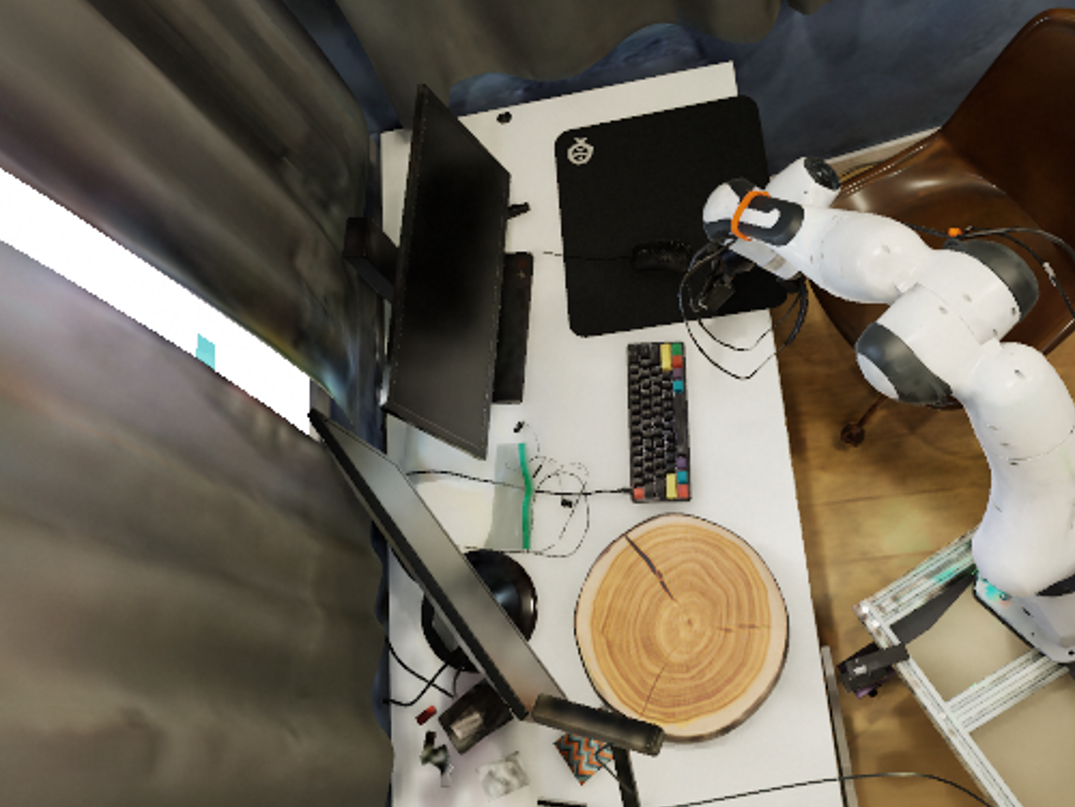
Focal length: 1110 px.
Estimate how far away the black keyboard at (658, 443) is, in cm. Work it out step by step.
Actual size ≈ 29.3 cm
Endpoints: (655, 342), (661, 503)
Size in pixels = √((661 - 655)² + (503 - 342)²) = 161 px
Depth = focal length · actual size / size in pixels = 1110 · 29.3 / 161 = 202.0 cm
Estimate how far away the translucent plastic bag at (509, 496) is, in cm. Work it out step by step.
Actual size ≈ 19.3 cm
Endpoints: (508, 548), (512, 443)
Size in pixels = √((512 - 508)² + (548 - 443)²) = 105 px
Depth = focal length · actual size / size in pixels = 1110 · 19.3 / 105 = 204.0 cm
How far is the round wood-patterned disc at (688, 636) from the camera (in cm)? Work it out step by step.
Actual size ≈ 35.1 cm
Endpoints: (603, 551), (759, 707)
Size in pixels = √((759 - 603)² + (707 - 551)²) = 221 px
Depth = focal length · actual size / size in pixels = 1110 · 35.1 / 221 = 176.3 cm
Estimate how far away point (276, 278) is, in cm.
160.2
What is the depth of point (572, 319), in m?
2.101
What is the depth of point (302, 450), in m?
1.689
